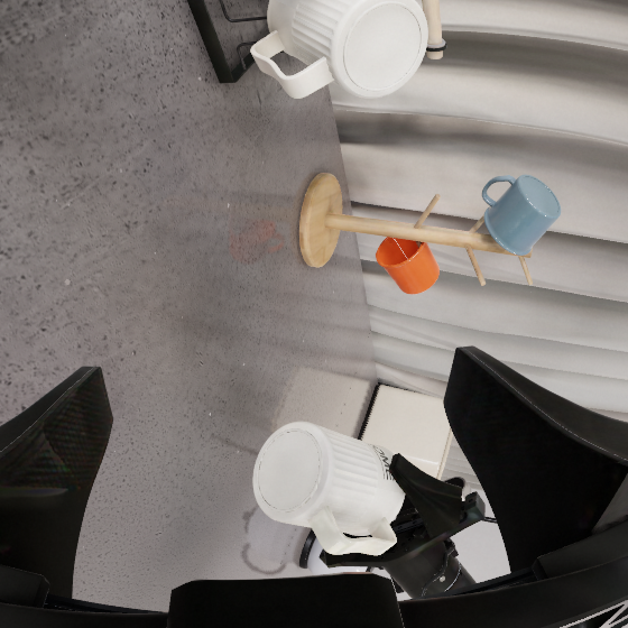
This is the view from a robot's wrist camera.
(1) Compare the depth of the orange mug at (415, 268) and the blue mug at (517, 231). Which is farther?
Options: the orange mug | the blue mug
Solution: the orange mug
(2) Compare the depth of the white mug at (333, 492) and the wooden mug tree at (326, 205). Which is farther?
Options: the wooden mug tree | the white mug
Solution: the wooden mug tree
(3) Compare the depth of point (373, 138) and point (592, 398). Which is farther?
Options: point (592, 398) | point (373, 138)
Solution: point (592, 398)
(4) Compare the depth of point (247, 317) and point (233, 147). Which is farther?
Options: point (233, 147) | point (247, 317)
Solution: point (247, 317)
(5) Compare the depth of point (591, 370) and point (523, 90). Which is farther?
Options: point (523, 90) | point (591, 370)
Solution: point (591, 370)
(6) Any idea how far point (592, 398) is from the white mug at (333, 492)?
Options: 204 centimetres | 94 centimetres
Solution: 94 centimetres
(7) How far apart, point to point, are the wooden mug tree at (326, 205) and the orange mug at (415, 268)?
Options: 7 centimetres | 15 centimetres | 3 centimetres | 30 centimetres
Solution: 15 centimetres
